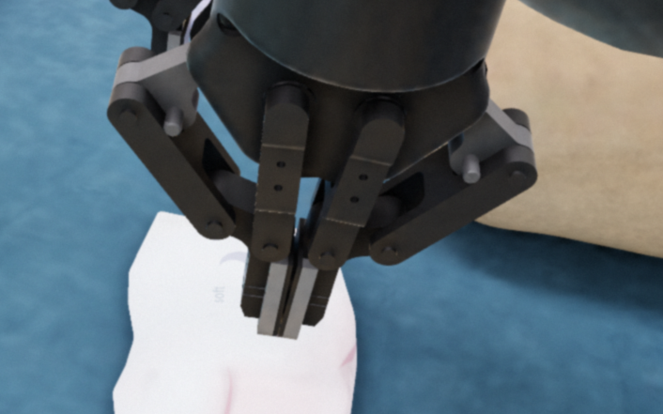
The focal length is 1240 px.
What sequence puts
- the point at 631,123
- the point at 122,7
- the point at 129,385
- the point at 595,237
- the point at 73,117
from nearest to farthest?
1. the point at 122,7
2. the point at 129,385
3. the point at 631,123
4. the point at 595,237
5. the point at 73,117

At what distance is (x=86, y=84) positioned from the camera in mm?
728

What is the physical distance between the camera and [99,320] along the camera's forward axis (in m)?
0.576

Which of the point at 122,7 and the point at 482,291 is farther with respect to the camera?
the point at 482,291

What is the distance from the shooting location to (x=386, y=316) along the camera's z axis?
2.018ft

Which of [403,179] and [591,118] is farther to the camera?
[591,118]

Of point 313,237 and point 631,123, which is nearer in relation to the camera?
point 313,237

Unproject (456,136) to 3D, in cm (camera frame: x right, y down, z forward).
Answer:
(3.7, -2.1, 36.5)

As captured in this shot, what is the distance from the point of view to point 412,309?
623 mm

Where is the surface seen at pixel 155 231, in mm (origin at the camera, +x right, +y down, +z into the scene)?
(-88, 12, 624)

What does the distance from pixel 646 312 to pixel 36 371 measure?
31.6cm

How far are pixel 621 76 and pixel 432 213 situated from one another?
27.4 centimetres

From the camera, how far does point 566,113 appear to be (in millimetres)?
609

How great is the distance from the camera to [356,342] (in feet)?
1.958

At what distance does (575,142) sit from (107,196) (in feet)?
0.791

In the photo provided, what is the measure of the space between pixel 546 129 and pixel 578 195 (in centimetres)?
4.1

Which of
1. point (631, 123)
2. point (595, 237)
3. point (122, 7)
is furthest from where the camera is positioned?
point (595, 237)

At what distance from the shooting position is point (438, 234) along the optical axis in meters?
0.374

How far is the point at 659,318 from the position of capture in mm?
653

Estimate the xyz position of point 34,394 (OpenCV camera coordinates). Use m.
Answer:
(-0.128, 0.081, 0.533)

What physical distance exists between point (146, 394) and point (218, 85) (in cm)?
22.0

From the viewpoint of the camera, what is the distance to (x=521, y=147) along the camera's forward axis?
35.8 cm

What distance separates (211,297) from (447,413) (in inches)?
4.74
